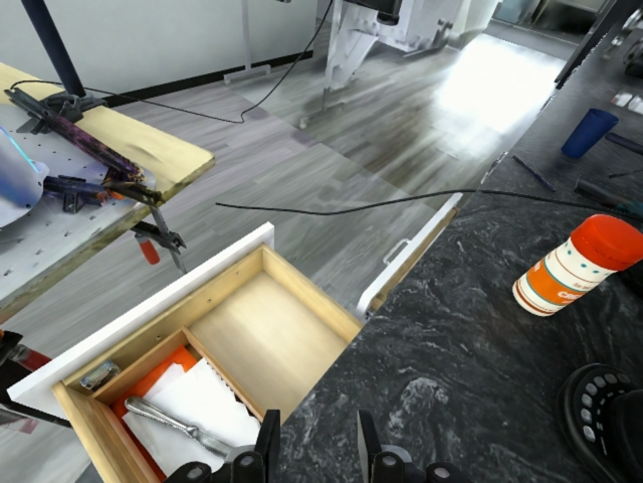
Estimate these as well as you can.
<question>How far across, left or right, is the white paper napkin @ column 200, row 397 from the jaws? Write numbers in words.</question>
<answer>one hundred ninety-two millimetres left</answer>
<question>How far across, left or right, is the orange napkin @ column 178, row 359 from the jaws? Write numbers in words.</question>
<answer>two hundred forty-three millimetres left</answer>
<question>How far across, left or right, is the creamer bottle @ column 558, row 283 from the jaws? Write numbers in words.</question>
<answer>three hundred forty-eight millimetres right</answer>
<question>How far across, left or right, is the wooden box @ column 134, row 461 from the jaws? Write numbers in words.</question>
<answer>two hundred thirty-five millimetres left</answer>
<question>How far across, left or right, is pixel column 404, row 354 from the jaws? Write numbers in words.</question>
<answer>one hundred eighteen millimetres right</answer>
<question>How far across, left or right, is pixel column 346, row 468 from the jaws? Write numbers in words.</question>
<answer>twenty-eight millimetres right</answer>
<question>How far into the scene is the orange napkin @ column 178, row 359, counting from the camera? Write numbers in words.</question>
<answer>four hundred ninety-seven millimetres</answer>
